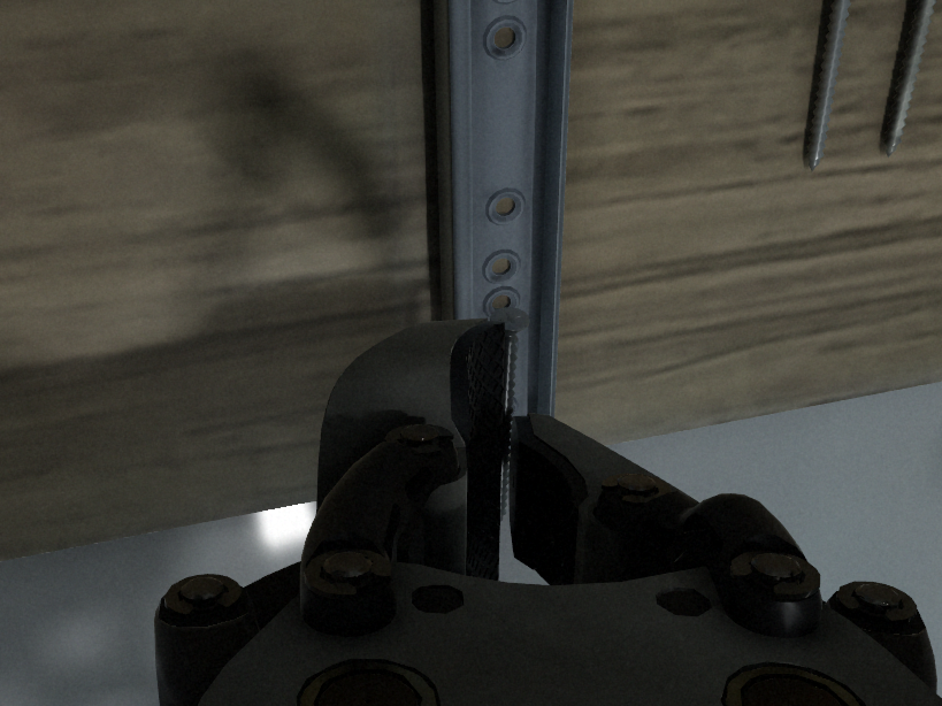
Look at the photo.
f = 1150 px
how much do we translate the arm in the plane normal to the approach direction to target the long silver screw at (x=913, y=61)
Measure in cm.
right: 7.6 and up: 6.4
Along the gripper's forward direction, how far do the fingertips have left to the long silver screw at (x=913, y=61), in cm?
3.0
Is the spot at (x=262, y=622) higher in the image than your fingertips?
no
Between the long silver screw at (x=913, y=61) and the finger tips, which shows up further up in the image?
the long silver screw at (x=913, y=61)
